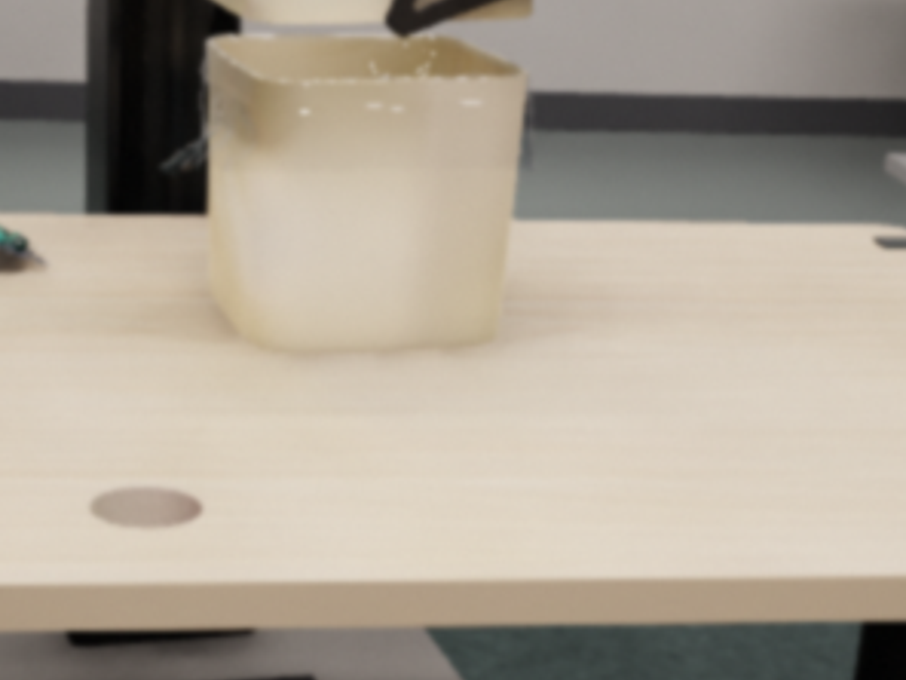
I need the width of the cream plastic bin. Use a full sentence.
The width across the cream plastic bin works out to 102 mm.
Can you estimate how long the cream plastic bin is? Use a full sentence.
Physically, the cream plastic bin is about 177 mm in length.
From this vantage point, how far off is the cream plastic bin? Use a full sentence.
The distance between the lens and the cream plastic bin is 1223 mm.
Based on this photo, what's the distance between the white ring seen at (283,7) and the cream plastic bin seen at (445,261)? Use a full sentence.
The real-world distance between the white ring seen at (283,7) and the cream plastic bin seen at (445,261) is approximately 166 mm.
